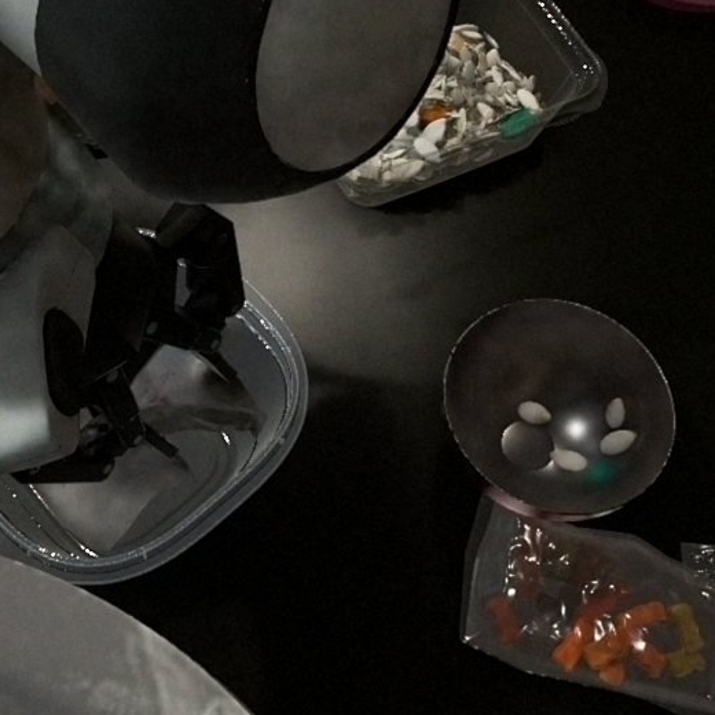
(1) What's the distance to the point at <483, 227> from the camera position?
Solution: 64.9 centimeters
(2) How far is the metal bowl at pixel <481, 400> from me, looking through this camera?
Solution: 57.9 centimeters
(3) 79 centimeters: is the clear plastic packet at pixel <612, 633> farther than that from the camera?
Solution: no
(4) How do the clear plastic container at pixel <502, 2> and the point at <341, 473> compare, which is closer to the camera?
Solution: the point at <341, 473>
